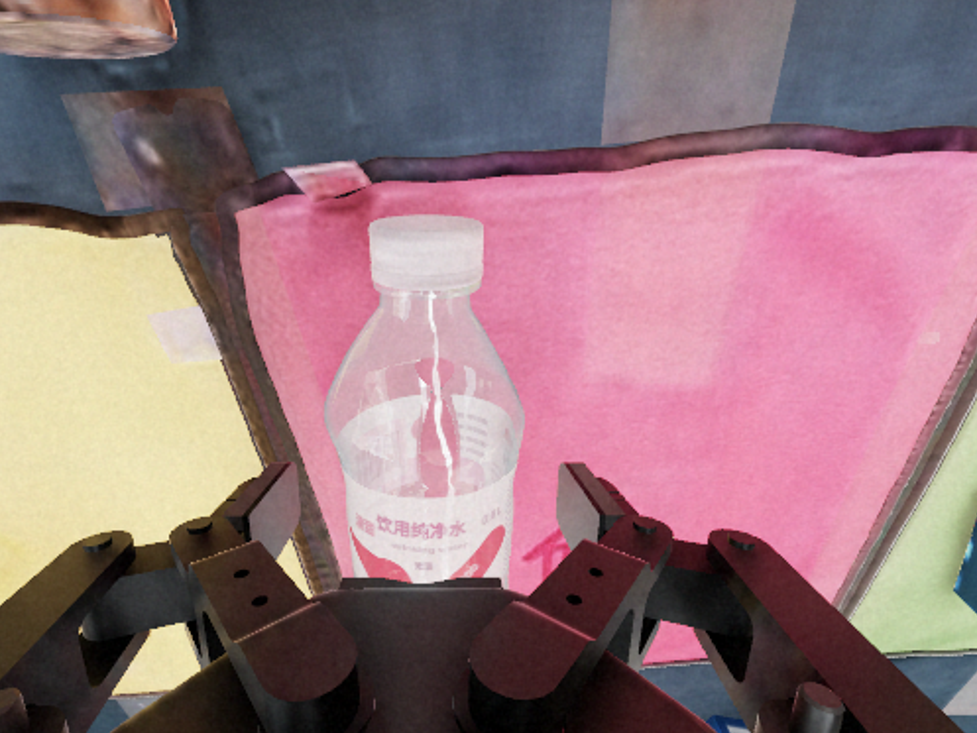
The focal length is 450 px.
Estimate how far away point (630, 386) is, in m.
0.189
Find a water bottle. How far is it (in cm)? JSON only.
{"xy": [415, 411], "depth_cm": 12.5}
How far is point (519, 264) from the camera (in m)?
0.163
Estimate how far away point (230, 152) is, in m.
0.145
